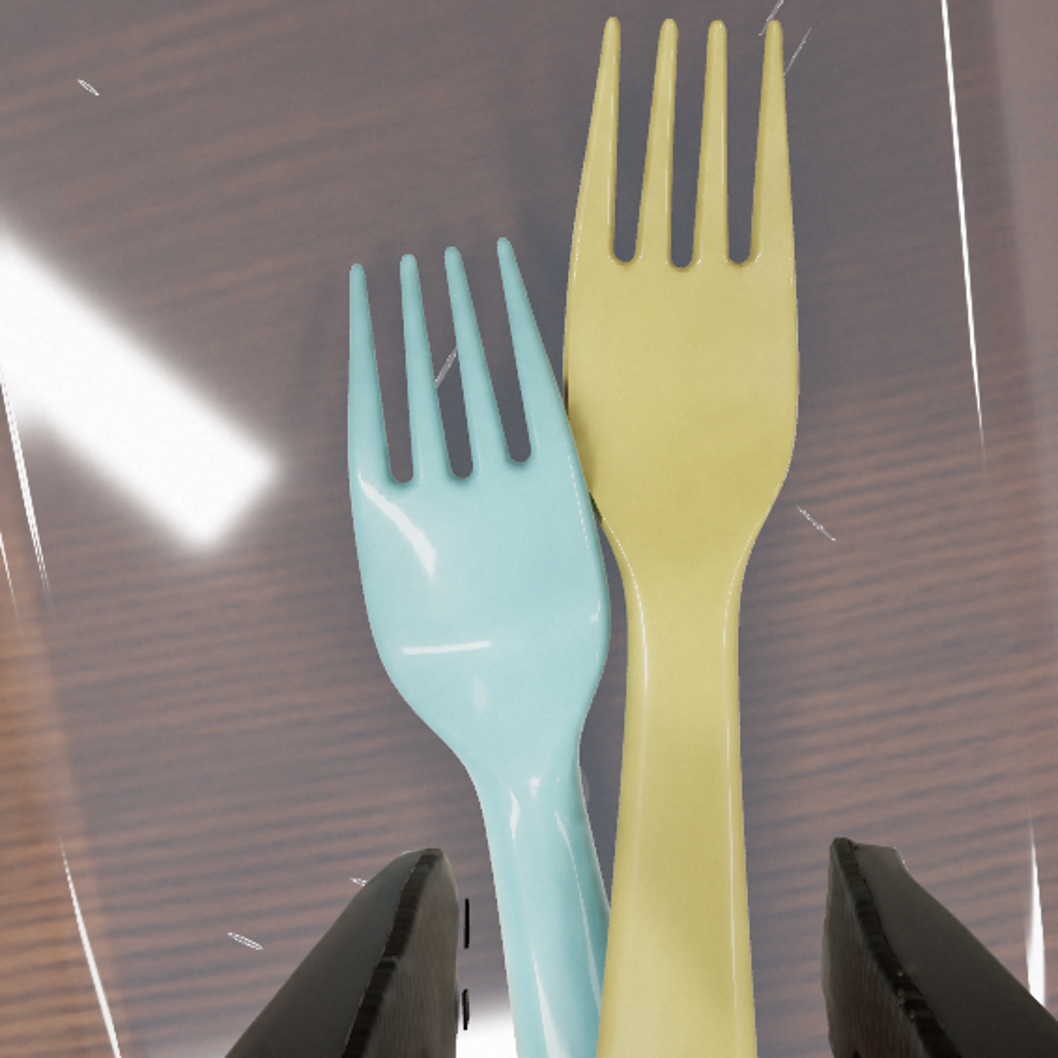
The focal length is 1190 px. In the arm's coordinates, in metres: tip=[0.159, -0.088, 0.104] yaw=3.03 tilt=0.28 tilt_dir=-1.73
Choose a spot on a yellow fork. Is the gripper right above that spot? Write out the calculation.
Yellow fork: at (673, 408)
Where the gripper would land: (627, 743)
Error right in the image ≈ 0.006 m
Error up in the image ≈ 0.034 m
Image right, in the arm's axes = (cos(yaw), sin(yaw)) = (cos(3.03), sin(3.03)) = (-0.994, 0.111)
Image up, in the arm's axes = (-sin(yaw), cos(yaw)) = (-0.111, -0.994)
Move = error right * image right + error up * image up = 0.006 * (-0.994, 0.111) + 0.034 * (-0.111, -0.994) = (-0.010, -0.033) m
Goal = tip + move = (0.159, -0.088) + (-0.010, -0.033) = (0.149, -0.121) m
Distance to move = sqrt((-0.010)^2 + (-0.033)^2) = 0.034 m
Lined up (within 0.02 m)? 0.034 >= 0.02, so no
